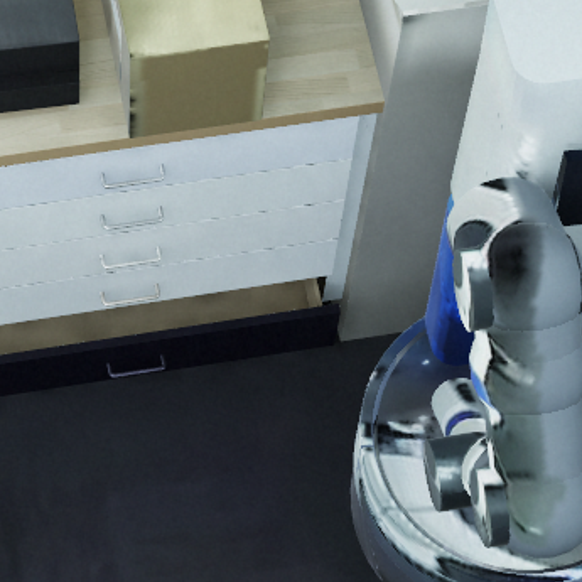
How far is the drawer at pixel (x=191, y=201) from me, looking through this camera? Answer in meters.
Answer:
4.51 meters.
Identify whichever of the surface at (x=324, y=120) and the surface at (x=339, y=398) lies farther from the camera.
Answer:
The surface at (x=339, y=398).
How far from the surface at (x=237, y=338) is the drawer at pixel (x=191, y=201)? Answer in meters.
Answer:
0.42 meters.
